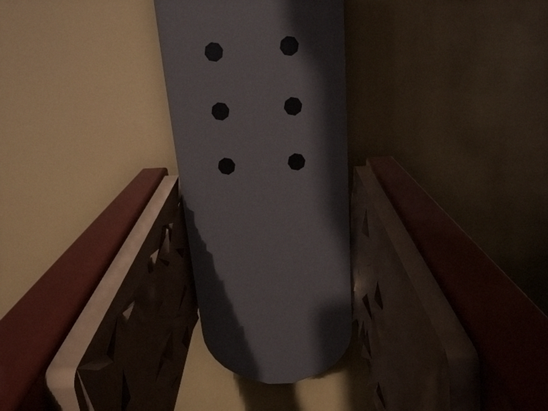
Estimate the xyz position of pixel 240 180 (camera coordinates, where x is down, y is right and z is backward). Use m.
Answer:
(-0.003, -0.004, -0.062)

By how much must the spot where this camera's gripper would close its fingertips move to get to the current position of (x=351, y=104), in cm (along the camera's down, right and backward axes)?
(-2.3, 1.4, -1.3)

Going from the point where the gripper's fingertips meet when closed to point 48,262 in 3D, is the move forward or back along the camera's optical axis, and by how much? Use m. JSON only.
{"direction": "forward", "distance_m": 0.026}

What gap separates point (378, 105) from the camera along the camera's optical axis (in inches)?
3.24

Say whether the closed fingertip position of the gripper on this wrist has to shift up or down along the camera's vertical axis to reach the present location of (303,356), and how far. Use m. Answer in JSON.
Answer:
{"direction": "down", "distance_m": 0.017}

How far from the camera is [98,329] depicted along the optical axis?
0.114ft

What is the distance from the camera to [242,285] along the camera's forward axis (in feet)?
0.22

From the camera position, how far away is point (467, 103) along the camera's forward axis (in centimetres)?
8.1

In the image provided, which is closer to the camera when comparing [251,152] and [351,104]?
[251,152]

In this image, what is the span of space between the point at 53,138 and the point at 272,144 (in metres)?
0.05

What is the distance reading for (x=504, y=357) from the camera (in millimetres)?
29

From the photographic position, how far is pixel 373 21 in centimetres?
7.9

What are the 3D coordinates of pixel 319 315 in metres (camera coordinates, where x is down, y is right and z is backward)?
(0.016, 0.006, -0.068)

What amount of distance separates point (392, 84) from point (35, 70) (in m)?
0.06

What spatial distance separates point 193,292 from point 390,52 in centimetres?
5.0

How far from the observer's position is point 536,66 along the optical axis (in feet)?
0.26

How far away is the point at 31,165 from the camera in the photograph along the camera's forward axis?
91mm

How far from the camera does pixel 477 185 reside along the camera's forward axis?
0.278 ft

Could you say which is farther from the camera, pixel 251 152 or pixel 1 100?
pixel 1 100

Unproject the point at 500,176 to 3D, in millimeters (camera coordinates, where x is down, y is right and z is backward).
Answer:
(-5, 40, -84)

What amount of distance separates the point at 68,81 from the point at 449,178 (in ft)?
0.23

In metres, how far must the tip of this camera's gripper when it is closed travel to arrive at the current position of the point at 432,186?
0.03

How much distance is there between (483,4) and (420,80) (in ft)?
0.05
